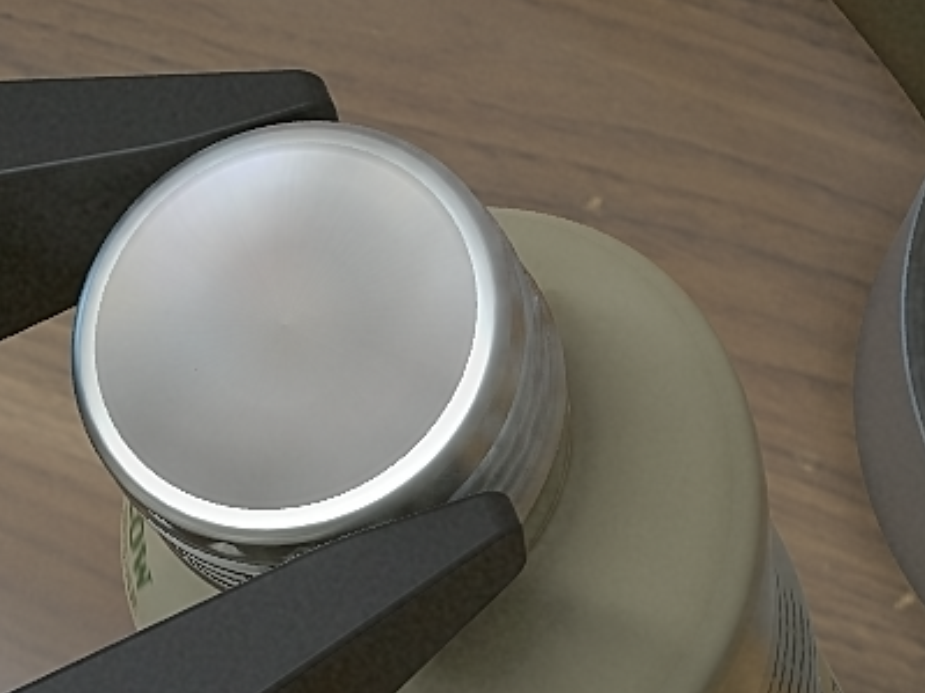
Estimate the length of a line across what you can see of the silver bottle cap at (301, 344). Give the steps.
True span ≈ 3.9 cm
Edges: (76, 397), (540, 289)
Span in pixels = sqrt((540 - 76)^2 + (397 - 289)^2) = 476 px
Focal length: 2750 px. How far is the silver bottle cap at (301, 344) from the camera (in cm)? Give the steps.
Depth = focal length * true span / span in pixels = 2750 * 3.9 / 476 = 22.5 cm
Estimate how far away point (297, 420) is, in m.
0.221
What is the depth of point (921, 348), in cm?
45.5
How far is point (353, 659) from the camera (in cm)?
21.7
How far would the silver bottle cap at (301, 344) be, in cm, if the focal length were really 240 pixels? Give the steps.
Depth = focal length * true span / span in pixels = 240 * 3.9 / 476 = 2.0 cm
